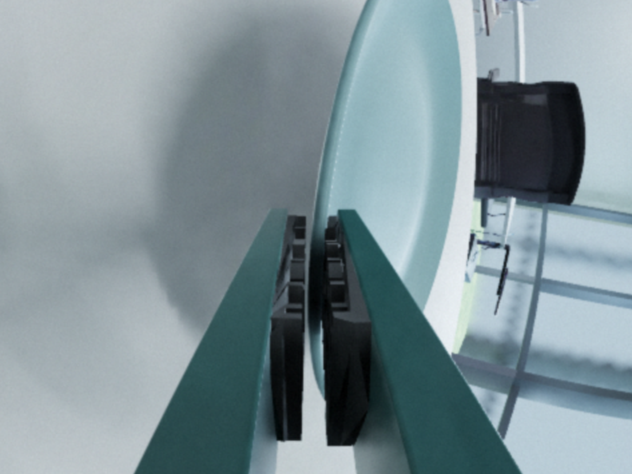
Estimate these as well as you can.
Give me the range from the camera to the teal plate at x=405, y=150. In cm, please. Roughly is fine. 15 cm, roughly.
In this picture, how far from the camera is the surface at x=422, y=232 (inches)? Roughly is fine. Close to 8 in.
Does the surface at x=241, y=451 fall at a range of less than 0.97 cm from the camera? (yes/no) No
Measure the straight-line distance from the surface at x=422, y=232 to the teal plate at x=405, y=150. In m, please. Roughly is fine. About 0.07 m, straight-line.
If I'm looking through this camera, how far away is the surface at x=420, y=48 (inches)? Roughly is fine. Its depth is about 6 in.
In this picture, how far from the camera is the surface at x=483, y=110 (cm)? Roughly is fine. 125 cm, roughly.
